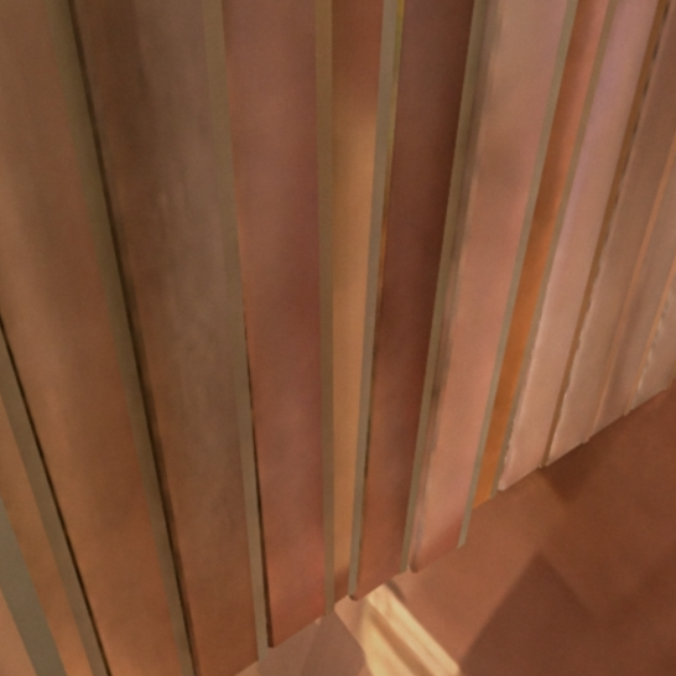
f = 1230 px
The camera depth at the point at (286, 427) is 0.165 metres.
Between the point at (253, 169) and the point at (204, 461), the one lying at greater depth is the point at (204, 461).
The camera sees the point at (469, 43) at a depth of 0.150 metres.
The depth of the point at (77, 670) is 0.171 metres.
The image puts the point at (292, 468) at a depth of 0.173 metres.
The image puts the point at (281, 568) at a depth of 0.189 metres.
Between the point at (253, 169) and the point at (469, 43), the distance is 0.036 metres.
A straight line from the point at (204, 461) to the point at (292, 468) would be 0.020 metres long.
